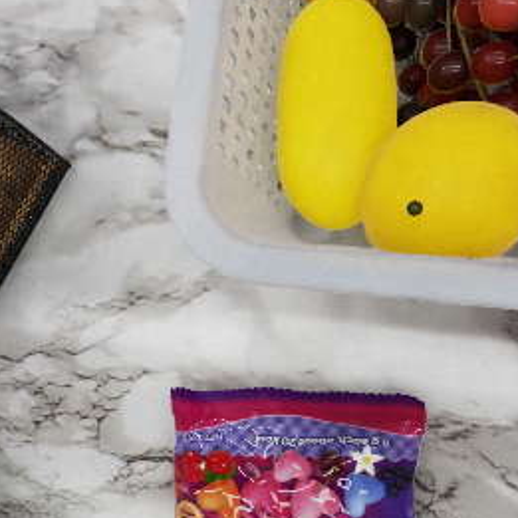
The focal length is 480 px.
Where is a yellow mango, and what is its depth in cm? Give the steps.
Location: (322, 135)
Edges: (277, 111), (396, 111)
Size in the image = 396 − 277 = 119 px
Actual size ≈ 5.4 cm
Depth = focal length × actual size / size in the image = 480 × 5.4 / 119 = 21.8 cm
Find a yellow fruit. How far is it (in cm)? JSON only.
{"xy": [429, 207], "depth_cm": 17.1}
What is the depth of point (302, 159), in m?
0.210
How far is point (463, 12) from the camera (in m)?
0.194
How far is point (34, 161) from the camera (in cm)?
30.1
